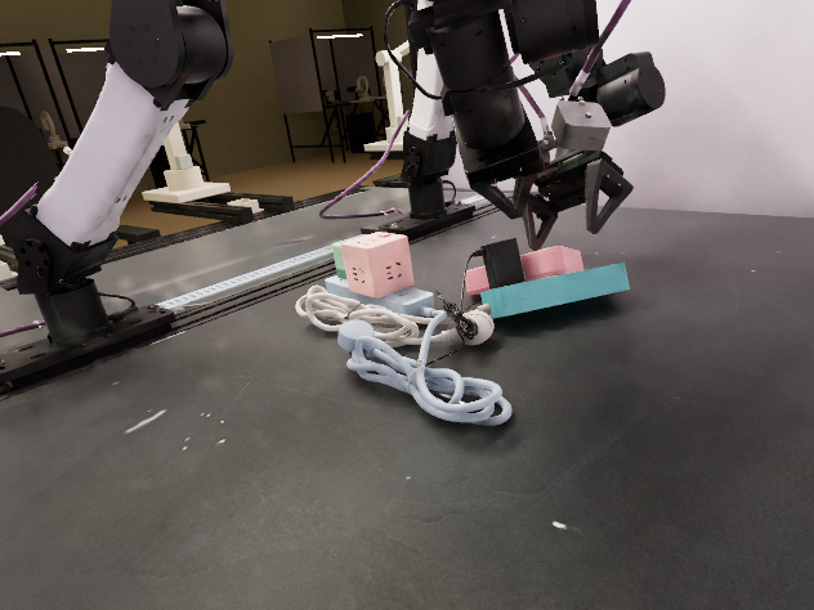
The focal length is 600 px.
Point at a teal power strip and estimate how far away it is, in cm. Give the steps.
Pixel: (505, 303)
Endpoints: (476, 307), (627, 276)
Size in pixels = √((627 − 476)² + (307 − 276)²) = 154 px
Real size ≈ 16.9 cm
Depth = focal length × real size / size in pixels = 600 × 16.9 / 154 = 65.8 cm
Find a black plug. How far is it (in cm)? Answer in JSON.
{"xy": [497, 268], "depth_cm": 64.1}
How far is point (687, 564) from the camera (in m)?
0.326
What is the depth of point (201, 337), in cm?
71.8
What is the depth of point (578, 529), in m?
0.359
